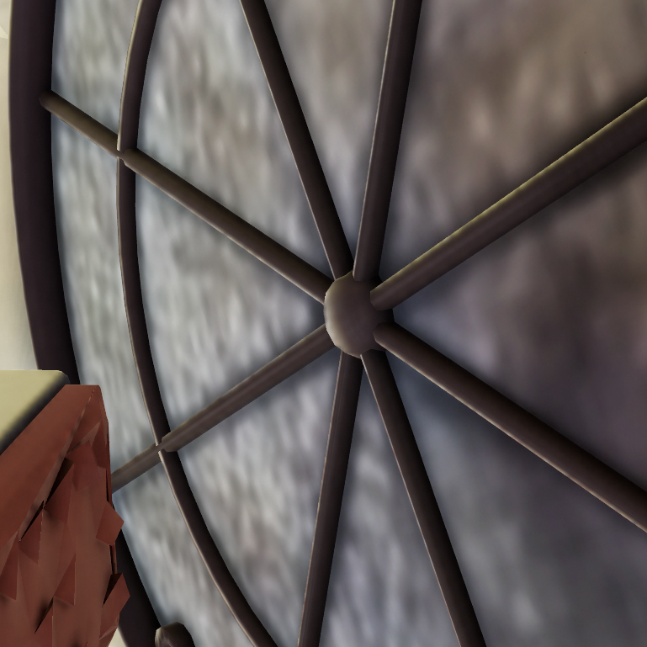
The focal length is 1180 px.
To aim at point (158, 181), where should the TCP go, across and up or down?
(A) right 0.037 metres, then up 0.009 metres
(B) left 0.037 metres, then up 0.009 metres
(B)
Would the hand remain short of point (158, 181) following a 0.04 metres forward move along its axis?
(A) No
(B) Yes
(B)
